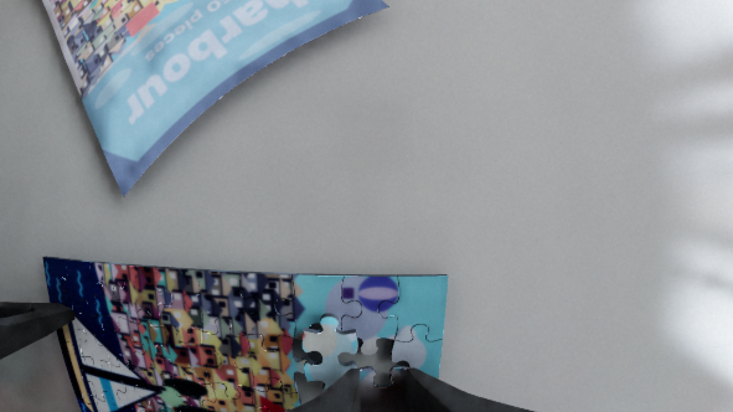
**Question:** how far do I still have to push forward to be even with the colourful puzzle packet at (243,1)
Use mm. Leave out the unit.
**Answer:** 6

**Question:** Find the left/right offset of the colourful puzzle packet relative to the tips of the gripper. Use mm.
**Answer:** left by 40

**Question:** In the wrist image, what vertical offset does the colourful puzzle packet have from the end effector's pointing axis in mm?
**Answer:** up by 111

